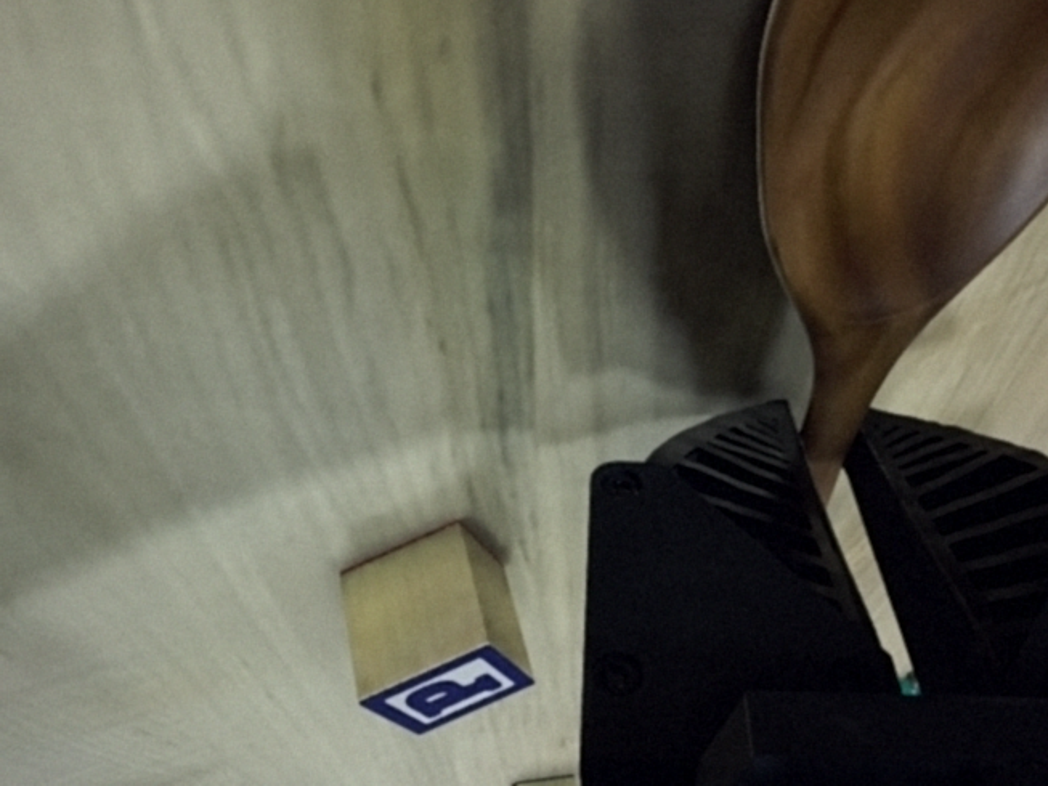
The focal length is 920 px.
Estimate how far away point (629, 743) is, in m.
0.109
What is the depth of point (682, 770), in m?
0.109
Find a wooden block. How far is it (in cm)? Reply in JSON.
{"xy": [440, 644], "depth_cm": 18.7}
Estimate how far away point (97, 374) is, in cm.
14.0
